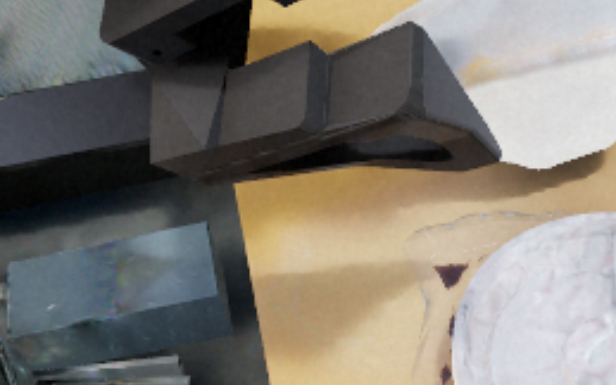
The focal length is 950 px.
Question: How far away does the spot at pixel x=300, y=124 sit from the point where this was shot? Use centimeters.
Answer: 19.1 centimetres

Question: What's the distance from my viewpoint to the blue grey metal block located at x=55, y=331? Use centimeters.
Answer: 63.5 centimetres

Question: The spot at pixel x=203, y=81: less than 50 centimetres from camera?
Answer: yes

